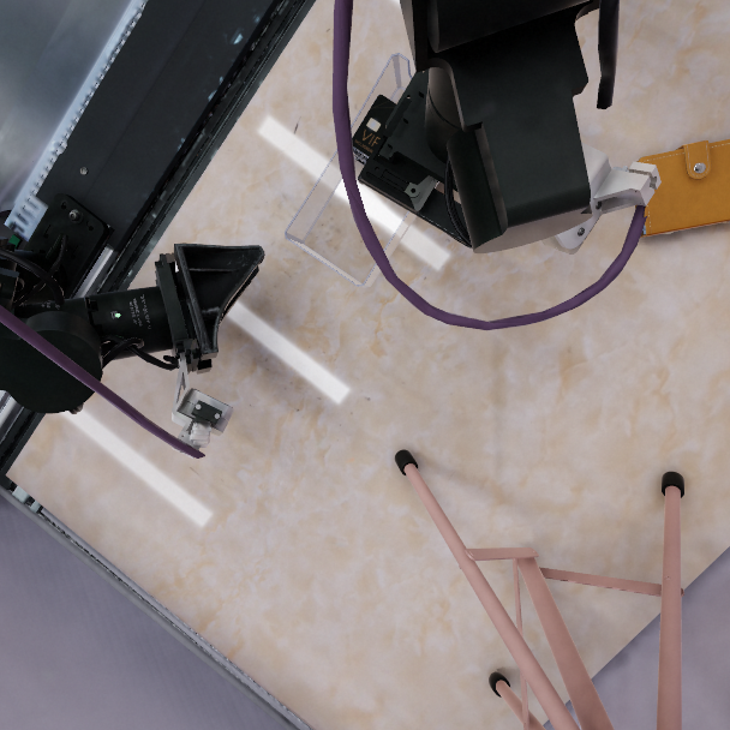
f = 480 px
A straight line from point 147,491 to the pink folding stand at 669,690 would be 54.4cm long.
The z-distance from the camera to point 561,47 is 19.2cm.
Between the pink folding stand at 669,690 and point 147,491, the one that comes first in depth is the pink folding stand at 669,690.
